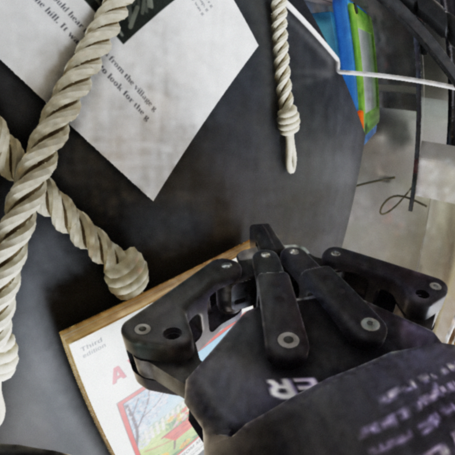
### Would lining up on the spot at pixel 279,51 mean heading right? Format: JSON
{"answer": true}

### How far away from the fingertips is the spot at pixel 240,41 in millimetres? Format: JSON
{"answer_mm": 122}

### sideways move needed to align with the spot at pixel 283,104 in millimetres? Format: JSON Use signs: + is right.
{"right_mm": 26}

### What's the range from the camera to the spot at pixel 279,51 in millimetres? Format: JSON
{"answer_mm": 174}

